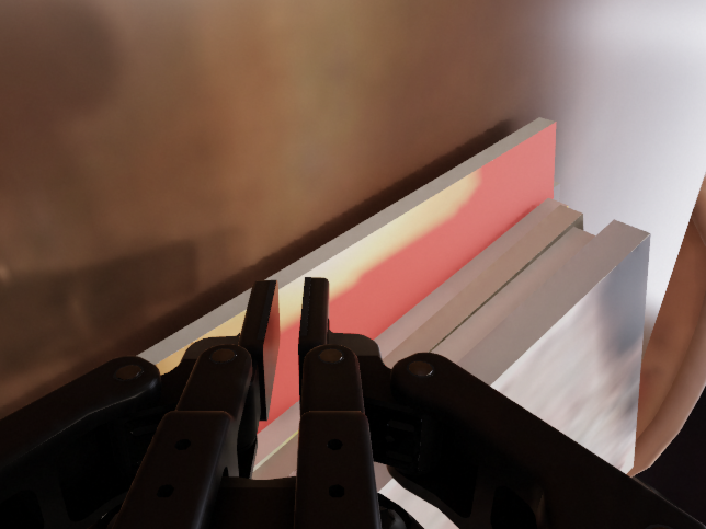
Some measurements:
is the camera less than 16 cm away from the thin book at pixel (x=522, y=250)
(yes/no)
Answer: no
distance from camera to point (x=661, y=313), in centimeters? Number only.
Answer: 58.4
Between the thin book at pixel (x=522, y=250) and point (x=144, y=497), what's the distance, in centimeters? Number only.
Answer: 20.7
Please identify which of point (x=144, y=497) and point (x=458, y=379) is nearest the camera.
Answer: point (x=144, y=497)
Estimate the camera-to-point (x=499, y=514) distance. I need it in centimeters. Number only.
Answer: 9.7
